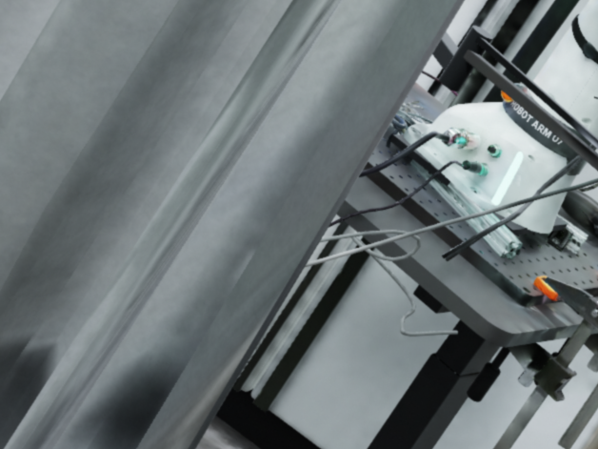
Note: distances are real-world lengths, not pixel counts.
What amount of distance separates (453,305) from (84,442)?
1426mm

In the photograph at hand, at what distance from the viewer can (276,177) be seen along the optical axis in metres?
2.500

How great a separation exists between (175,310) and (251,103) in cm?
19.5

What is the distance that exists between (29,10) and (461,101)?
3.035m

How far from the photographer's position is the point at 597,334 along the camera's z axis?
4324 millimetres

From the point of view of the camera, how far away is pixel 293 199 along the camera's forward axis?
247.8 cm

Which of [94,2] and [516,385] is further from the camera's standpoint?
[516,385]

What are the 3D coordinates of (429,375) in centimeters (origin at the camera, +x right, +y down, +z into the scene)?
(16.7, 19.2, 427.1)

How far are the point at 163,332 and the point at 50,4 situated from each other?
0.265 metres

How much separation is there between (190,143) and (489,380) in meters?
1.696

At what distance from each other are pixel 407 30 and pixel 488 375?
176.9 centimetres

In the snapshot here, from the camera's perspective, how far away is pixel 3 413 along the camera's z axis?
258.3cm

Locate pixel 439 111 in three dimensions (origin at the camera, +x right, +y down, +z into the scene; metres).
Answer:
(0.193, -0.156, 4.598)

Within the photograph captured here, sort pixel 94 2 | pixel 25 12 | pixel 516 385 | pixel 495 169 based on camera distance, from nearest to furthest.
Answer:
pixel 94 2, pixel 25 12, pixel 495 169, pixel 516 385

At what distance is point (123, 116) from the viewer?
2.444 metres

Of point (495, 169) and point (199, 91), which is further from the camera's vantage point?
point (495, 169)

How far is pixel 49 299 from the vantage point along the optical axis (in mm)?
2544

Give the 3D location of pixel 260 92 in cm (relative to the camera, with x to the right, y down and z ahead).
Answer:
(-2.8, -9.6, 244.9)

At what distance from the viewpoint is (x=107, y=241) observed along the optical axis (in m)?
2.537

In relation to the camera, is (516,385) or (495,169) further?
(516,385)

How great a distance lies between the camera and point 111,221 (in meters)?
2.530

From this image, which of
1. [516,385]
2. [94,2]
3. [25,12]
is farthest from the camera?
[516,385]

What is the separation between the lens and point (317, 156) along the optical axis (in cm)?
247.0
